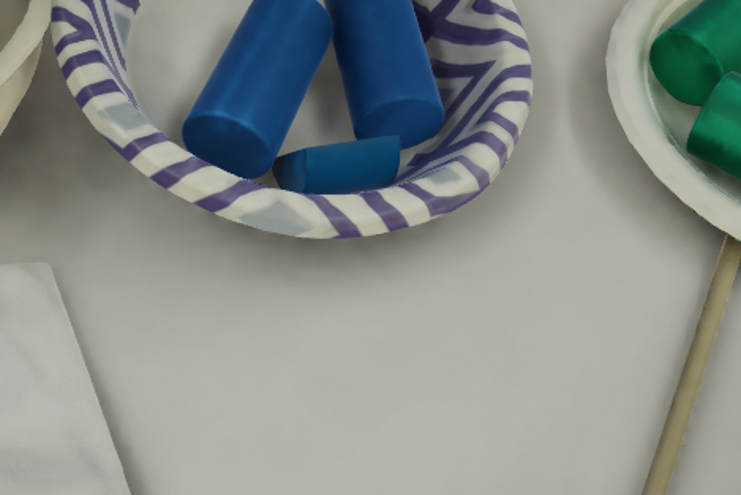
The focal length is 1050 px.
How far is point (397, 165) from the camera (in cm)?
30.9
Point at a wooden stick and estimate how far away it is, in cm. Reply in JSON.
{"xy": [730, 264], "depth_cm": 31.2}
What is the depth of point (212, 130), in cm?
30.7
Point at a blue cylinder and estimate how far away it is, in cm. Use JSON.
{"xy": [256, 57], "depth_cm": 31.6}
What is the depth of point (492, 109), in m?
0.32
